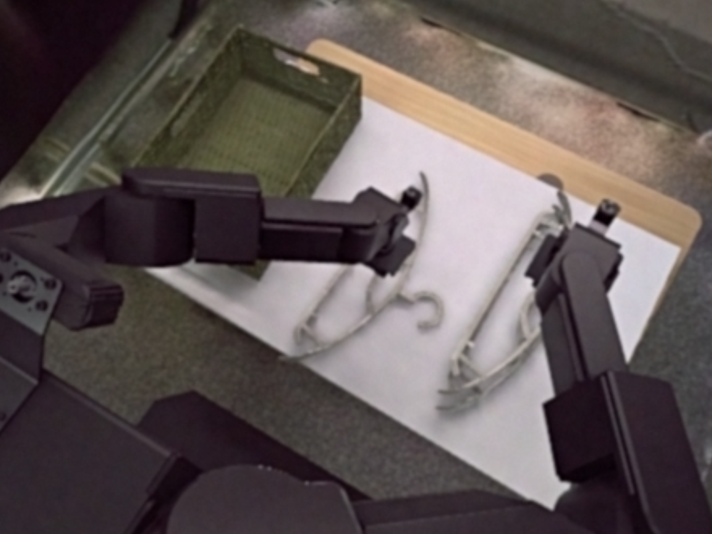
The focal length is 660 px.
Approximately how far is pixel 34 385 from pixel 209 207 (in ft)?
1.300

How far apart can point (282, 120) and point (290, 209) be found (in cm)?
48.0

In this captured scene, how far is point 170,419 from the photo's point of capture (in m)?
1.407

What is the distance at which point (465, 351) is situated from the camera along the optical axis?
41.12 inches

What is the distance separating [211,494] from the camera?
16.22 inches

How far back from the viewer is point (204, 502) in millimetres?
405

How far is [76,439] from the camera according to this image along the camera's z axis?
1.338ft

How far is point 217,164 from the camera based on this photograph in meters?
1.220

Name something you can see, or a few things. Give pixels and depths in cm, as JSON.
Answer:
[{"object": "green woven basket", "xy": [271, 104], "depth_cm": 127.8}]

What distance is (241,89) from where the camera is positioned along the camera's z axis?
1.294 m

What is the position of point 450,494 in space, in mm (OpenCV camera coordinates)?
(73, 175, 506)

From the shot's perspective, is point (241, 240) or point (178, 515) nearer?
point (178, 515)

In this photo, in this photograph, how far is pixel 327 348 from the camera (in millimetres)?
1053

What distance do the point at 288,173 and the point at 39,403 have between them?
83.5cm

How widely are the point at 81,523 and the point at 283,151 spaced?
92.1 centimetres

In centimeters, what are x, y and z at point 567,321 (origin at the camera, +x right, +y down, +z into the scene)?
(21.6, 5.6, 68.2)

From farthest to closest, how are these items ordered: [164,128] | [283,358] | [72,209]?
[164,128]
[283,358]
[72,209]

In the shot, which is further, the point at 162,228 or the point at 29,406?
the point at 162,228
